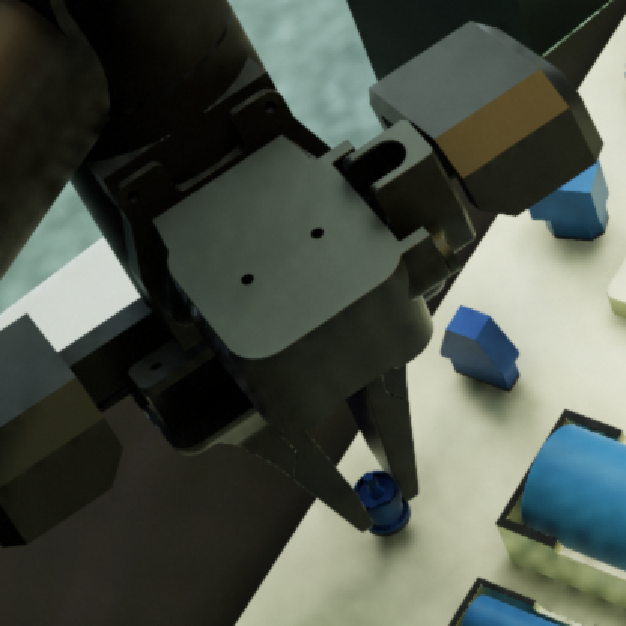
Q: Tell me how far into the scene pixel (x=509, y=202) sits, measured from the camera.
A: 749 millimeters, roughly.
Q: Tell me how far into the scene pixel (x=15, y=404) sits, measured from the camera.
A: 734 millimeters, roughly.
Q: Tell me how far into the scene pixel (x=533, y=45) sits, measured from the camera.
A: 969 millimeters, roughly.
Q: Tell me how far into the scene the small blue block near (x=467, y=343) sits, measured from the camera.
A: 819 millimeters, roughly.
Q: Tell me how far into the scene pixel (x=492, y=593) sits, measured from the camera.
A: 786 millimeters, roughly.
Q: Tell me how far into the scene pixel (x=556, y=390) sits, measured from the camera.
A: 830 millimeters, roughly.
